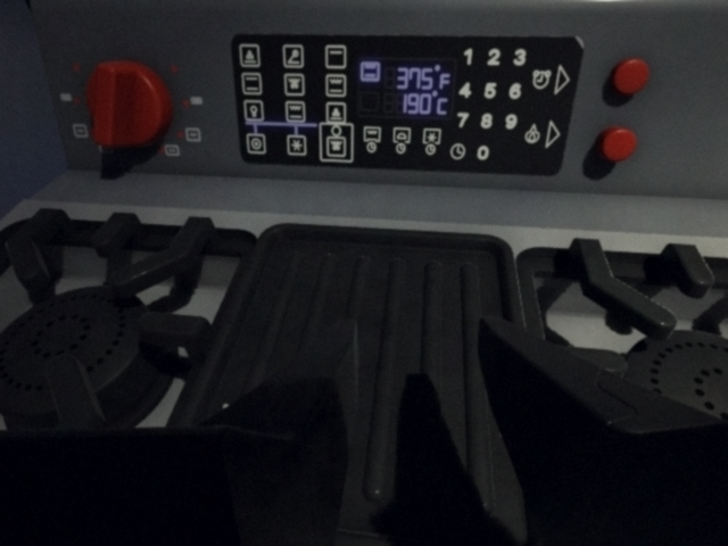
forward distance from fingertips along the approach axis to point <419, 314>: 4.7 centimetres
closer to TCP (point <183, 35>/point <381, 105>): Point <381, 105>
sideways move to point <419, 314>: Right: 0.6 centimetres
